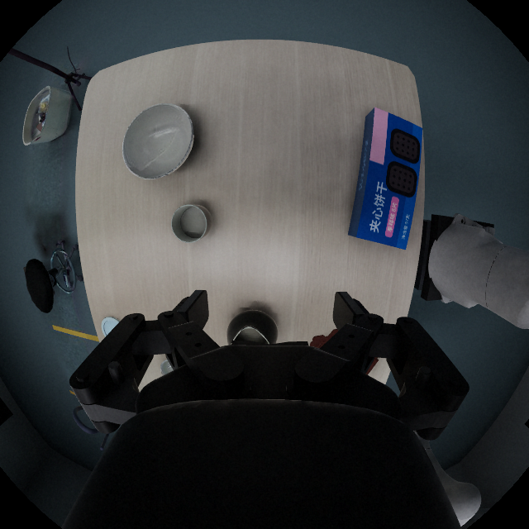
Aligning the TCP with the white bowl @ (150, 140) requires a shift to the left.
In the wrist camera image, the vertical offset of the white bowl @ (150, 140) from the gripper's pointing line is 0.19 m up.
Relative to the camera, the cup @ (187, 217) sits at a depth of 0.36 m.
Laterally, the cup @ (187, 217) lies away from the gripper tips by 0.14 m left.
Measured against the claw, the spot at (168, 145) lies left.
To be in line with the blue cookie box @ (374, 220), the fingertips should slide 0.16 m right.
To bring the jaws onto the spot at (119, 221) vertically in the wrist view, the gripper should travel 0.05 m up.
